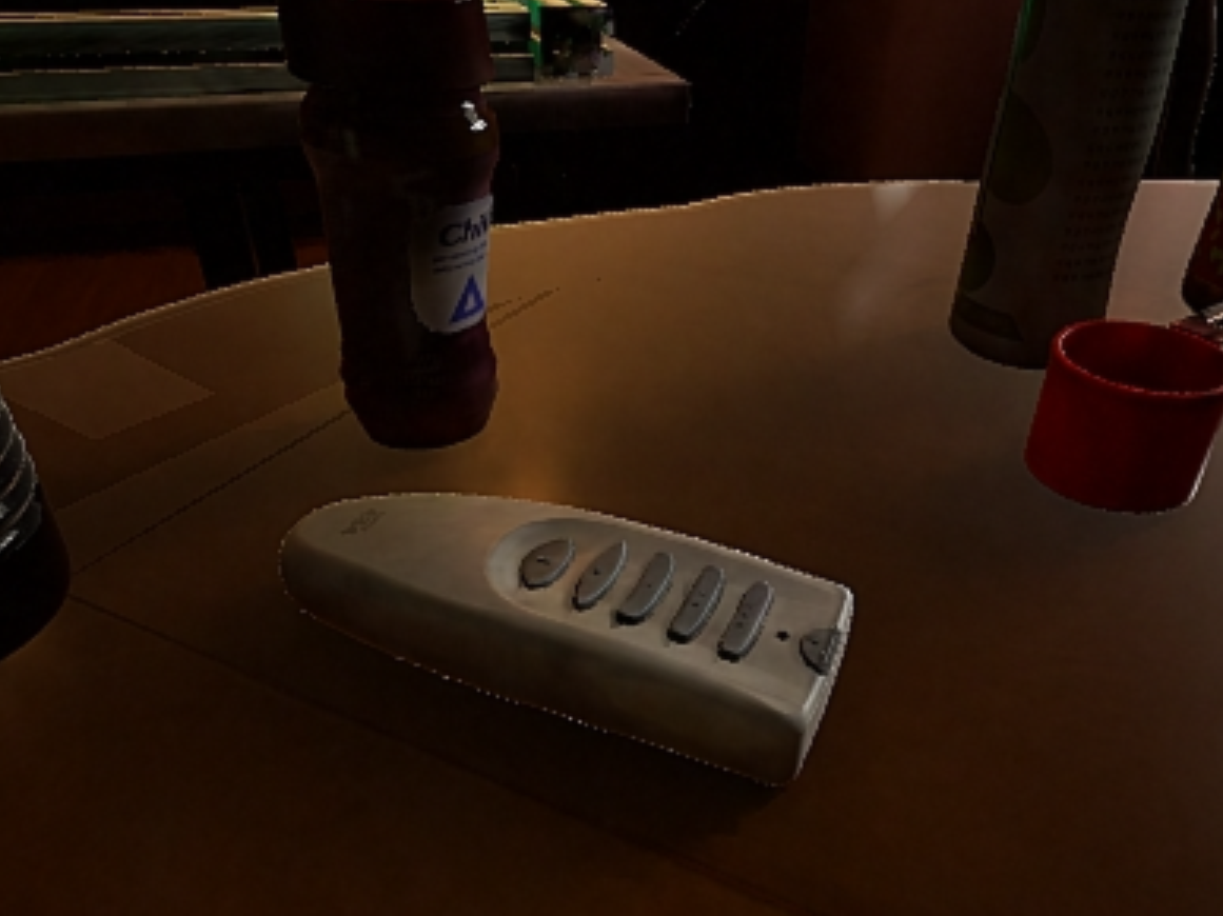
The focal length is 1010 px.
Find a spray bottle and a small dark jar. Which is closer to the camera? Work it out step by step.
Spray bottle: pixel (1104, 71), depth ≈ 29.6 cm
Small dark jar: pixel (412, 203), depth ≈ 25.1 cm
Depths: 25.1 < 29.6
Answer: small dark jar
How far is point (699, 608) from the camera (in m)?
0.208
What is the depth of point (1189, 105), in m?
0.938
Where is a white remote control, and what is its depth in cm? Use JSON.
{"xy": [598, 598], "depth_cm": 21.0}
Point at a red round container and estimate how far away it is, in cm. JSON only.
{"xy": [1104, 418], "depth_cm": 27.0}
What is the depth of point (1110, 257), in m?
0.338
